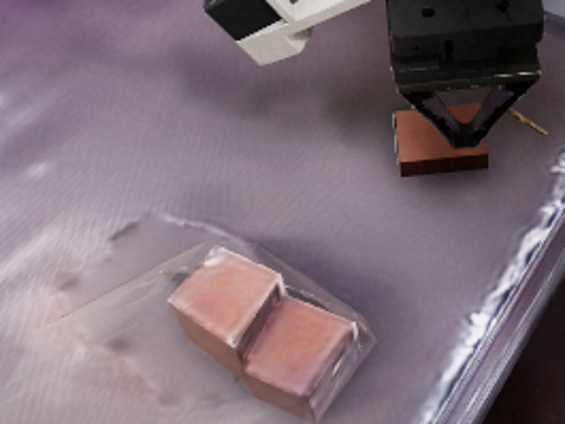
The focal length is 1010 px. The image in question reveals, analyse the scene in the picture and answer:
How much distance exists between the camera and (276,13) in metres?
0.455

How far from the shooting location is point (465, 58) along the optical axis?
42.6 centimetres

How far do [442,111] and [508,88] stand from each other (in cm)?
4.0

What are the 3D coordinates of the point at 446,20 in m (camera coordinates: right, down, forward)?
(0.068, -0.080, 0.417)

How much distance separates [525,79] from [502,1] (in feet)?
0.120

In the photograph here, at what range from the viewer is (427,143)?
1.757 feet

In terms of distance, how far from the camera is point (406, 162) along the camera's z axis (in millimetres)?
532

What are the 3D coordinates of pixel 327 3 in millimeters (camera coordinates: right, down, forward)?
(20, -92, 443)

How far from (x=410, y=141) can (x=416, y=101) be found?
0.079m

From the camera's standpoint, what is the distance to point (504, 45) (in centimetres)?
41.9

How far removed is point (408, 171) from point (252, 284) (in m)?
0.120

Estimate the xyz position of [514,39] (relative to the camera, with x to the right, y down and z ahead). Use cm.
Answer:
(9.7, -7.2, 41.6)

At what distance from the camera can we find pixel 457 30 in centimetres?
41.3

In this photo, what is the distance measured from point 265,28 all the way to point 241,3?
0.74 inches

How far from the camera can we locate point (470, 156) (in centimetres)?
52.7

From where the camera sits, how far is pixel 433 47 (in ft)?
1.381

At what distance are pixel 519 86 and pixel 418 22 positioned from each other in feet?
0.212

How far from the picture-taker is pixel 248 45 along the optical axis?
47.2 cm
